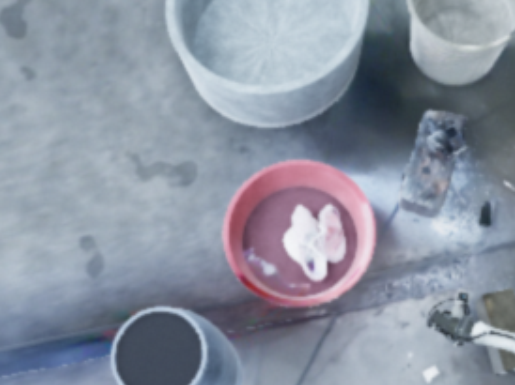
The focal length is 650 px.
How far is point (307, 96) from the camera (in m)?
2.361
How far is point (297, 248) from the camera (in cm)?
236.0
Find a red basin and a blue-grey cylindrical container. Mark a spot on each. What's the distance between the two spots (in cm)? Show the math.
Red basin: pixel (273, 207), depth ≈ 242.3 cm
Blue-grey cylindrical container: pixel (177, 354), depth ≈ 174.0 cm
Offset in the image plane ≈ 52.6 cm
Depth offset = 242.3 - 174.0 = 68.3 cm
Straight-line distance = √(offset in the image plane² + depth offset²) = √(52.6² + 68.3²) = 86.2 cm
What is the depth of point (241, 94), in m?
2.304
